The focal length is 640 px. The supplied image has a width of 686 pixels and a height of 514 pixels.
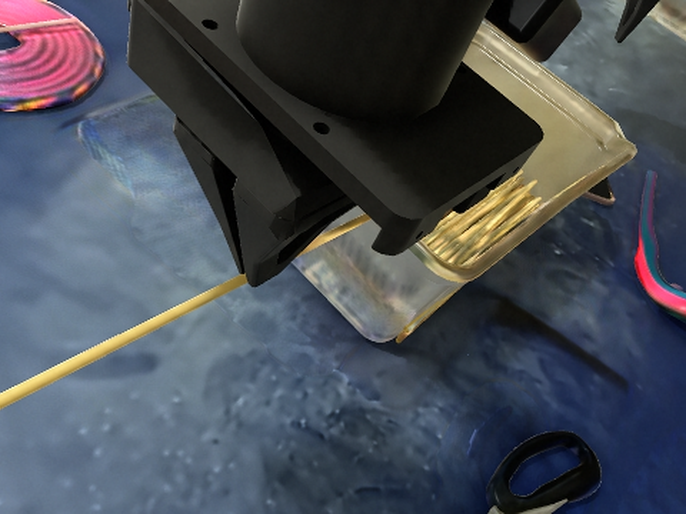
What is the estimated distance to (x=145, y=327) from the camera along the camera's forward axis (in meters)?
0.201

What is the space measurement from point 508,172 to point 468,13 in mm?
47

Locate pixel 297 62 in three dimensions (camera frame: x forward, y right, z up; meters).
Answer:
(0.141, -0.010, 0.043)

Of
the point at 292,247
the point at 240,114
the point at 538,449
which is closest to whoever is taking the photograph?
the point at 240,114

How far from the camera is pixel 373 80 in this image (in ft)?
0.463

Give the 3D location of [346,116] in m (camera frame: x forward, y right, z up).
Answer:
(0.149, 0.001, 0.033)

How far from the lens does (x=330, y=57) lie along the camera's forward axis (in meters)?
0.138

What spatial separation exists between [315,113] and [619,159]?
0.398 meters

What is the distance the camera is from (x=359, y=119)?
150 millimetres

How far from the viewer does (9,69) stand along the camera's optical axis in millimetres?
448

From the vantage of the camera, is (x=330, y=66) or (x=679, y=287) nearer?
(x=330, y=66)

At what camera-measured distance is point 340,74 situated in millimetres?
140

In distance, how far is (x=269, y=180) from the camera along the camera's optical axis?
15.9 cm

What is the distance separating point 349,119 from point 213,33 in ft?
0.128

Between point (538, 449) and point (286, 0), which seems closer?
point (286, 0)

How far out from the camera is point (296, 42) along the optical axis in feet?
0.455
